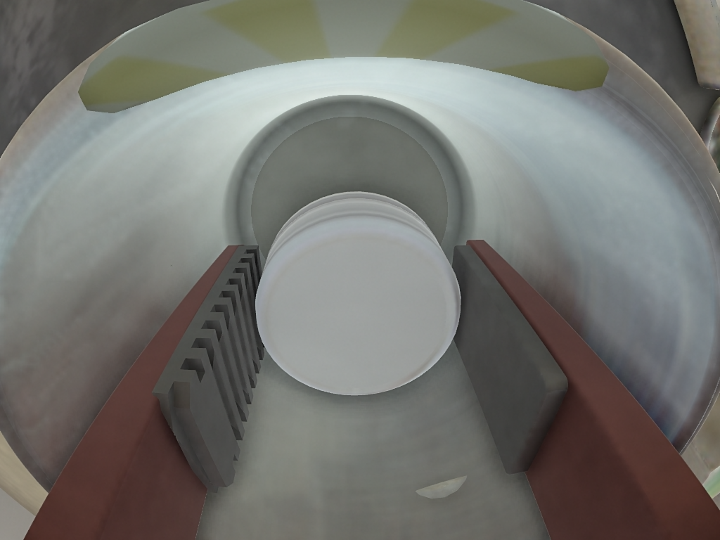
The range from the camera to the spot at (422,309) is 7 centimetres.
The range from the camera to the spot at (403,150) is 10 centimetres.
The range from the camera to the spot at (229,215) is 10 centimetres.
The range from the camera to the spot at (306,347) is 7 centimetres.
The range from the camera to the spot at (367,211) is 6 centimetres.
